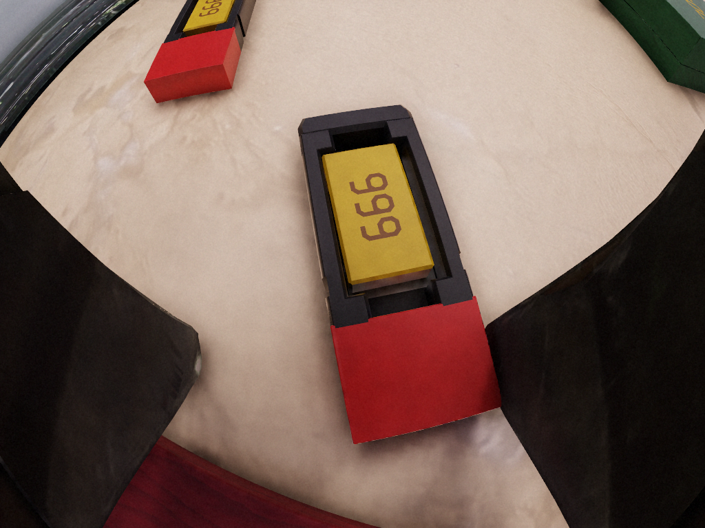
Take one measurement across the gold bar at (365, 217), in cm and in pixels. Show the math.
True size ~ 2.2 cm
Opposite edges: (335, 224), (416, 207)
Size in the image = sqrt((416 - 335)**2 + (224 - 207)**2) = 83 px
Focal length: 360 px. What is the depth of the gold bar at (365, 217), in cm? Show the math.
Distance from the camera = focal length * true size / size in the image = 360 * 2.2 / 83 = 9.5 cm
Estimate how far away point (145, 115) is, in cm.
12.6
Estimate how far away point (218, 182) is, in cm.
11.2
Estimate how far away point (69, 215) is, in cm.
11.1
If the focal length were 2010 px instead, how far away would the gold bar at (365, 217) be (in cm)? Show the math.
Distance from the camera = focal length * true size / size in the image = 2010 * 2.2 / 83 = 53.3 cm
